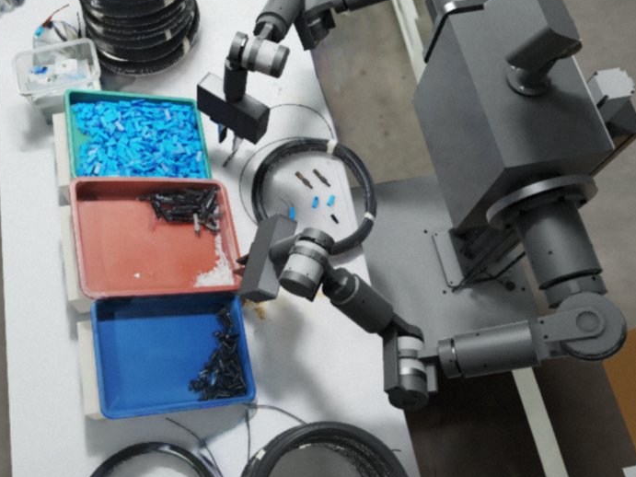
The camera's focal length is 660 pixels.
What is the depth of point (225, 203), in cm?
147.1
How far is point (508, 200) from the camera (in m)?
1.010
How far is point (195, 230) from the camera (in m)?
1.460
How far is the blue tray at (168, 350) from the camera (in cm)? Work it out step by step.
Actual span: about 31.4 cm
Opposite edges: (95, 360), (247, 345)
Apparent span = sqrt((247 - 95)^2 + (360 - 345)^2) = 153 px
Depth = focal length * actual span / apparent span = 660 * 31.4 / 153 = 135.5 cm
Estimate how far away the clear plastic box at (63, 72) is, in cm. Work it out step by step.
Actual span: about 18.6 cm
Opposite edges: (15, 83), (99, 64)
Apparent span = sqrt((99 - 15)^2 + (83 - 64)^2) = 86 px
Depth = focal length * actual span / apparent span = 660 * 18.6 / 86 = 142.7 cm
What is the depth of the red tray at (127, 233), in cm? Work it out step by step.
Actual span: about 35.2 cm
Opposite edges: (73, 239), (235, 229)
Apparent span = sqrt((235 - 73)^2 + (239 - 229)^2) = 162 px
Depth = focal length * actual span / apparent span = 660 * 35.2 / 162 = 143.4 cm
